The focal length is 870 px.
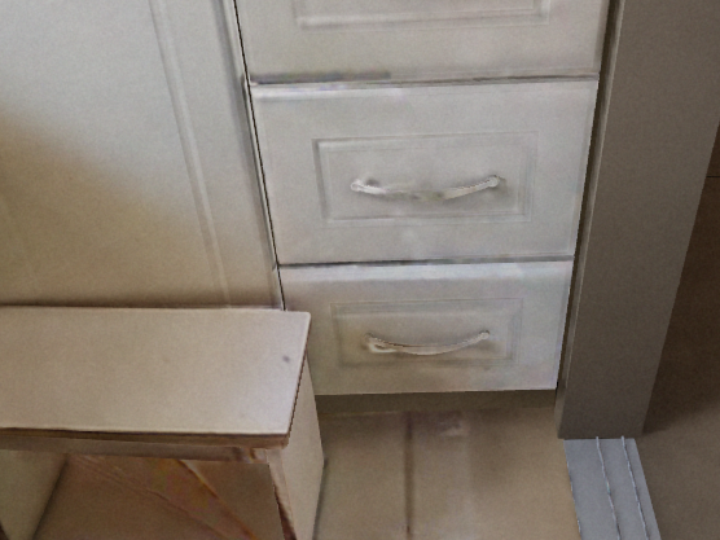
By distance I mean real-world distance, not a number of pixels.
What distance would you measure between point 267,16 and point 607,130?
0.325 m

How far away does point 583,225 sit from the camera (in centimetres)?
90.3

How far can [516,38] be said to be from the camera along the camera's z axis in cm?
74.5

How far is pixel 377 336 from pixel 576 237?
0.821 ft

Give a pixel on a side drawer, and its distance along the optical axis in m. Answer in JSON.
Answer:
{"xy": [510, 319], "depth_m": 0.970}

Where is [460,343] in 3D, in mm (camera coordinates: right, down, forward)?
(112, 83, 970)

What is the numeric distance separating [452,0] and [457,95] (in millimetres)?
90

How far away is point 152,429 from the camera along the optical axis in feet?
2.702

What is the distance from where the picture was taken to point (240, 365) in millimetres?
878

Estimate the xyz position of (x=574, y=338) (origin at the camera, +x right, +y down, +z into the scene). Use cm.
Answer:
(24.3, 7.8, 98.2)

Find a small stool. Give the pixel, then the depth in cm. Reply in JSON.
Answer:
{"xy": [52, 393], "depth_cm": 86.5}

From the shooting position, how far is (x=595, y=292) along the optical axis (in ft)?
3.062

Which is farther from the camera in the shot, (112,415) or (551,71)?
(112,415)

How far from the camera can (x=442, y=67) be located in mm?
765

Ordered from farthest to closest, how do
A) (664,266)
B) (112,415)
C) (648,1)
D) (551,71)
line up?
(664,266), (112,415), (551,71), (648,1)

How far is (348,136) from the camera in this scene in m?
0.815

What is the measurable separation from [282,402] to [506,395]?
39.6 centimetres

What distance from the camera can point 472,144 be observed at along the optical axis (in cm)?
81.8

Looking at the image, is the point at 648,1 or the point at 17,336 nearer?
the point at 648,1
